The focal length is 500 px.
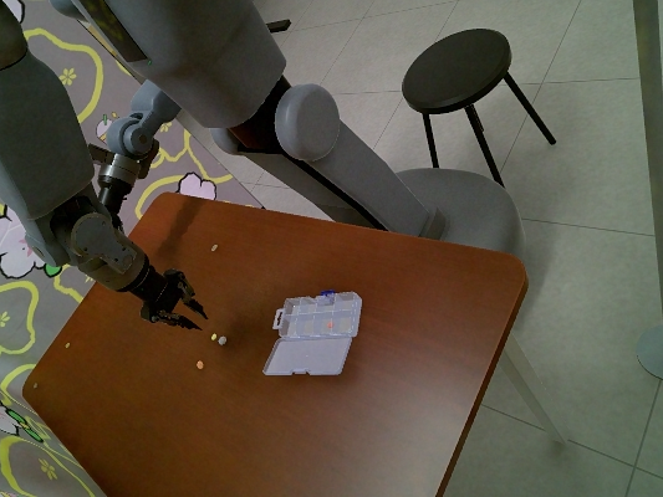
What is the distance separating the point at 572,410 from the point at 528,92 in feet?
3.899

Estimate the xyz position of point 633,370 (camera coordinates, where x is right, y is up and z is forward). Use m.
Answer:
(0.726, -0.295, 1.218)

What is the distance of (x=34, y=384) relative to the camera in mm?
1138

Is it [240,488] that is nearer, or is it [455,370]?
[455,370]

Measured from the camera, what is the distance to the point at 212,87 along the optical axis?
2.701 ft

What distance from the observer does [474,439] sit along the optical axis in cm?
131.1

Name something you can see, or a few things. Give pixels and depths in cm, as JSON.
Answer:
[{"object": "clear plastic compartment box", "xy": [304, 327], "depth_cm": 81.5}]

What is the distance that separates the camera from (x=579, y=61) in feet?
6.050

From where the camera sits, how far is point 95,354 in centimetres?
107.9

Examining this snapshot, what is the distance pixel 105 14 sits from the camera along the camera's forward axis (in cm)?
73.7

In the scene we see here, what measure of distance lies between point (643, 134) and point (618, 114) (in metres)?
0.121

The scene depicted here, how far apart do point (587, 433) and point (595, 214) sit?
63.5 cm

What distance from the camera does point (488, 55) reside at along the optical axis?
1.397 meters

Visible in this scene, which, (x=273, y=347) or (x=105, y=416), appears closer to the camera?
(x=273, y=347)

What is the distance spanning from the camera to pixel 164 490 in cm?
78.2

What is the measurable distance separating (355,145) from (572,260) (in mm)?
783

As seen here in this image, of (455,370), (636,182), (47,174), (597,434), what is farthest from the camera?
(636,182)

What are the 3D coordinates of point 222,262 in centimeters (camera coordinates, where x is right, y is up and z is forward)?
(-22.9, -3.0, 102.9)
